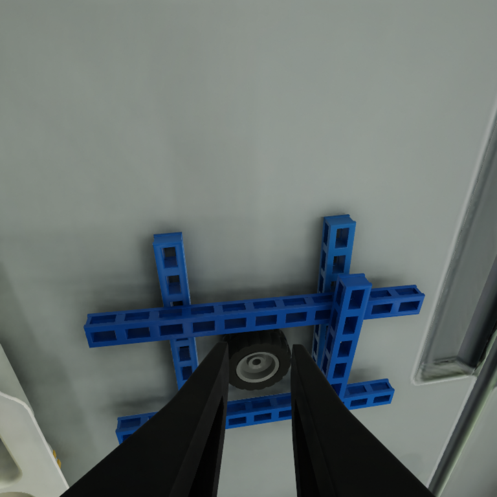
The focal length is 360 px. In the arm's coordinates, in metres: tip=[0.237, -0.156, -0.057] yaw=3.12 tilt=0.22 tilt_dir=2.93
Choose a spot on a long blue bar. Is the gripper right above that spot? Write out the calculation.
Long blue bar: pixel (167, 292)
Going straight down, the gripper lands at: (240, 279)
Error right in the picture ≈ -0.028 m
Error up in the picture ≈ 0.003 m
Picture right, in the arm's axes = (cos(yaw), sin(yaw)) = (cos(3.12), sin(3.12)) = (-1.000, 0.022)
Picture up, in the arm's axes = (-sin(yaw), cos(yaw)) = (-0.022, -1.000)
Move = error right * picture right + error up * picture up = -0.028 * (-1.000, 0.022) + 0.003 * (-0.022, -1.000) = (0.028, -0.004) m
Target = tip + move = (0.237, -0.156) + (0.028, -0.004) = (0.265, -0.160) m
Length of the move = sqrt(0.028^2 + (-0.004)^2) = 0.028 m
Lined up (within 0.02 m)? 0.028 >= 0.02, so no
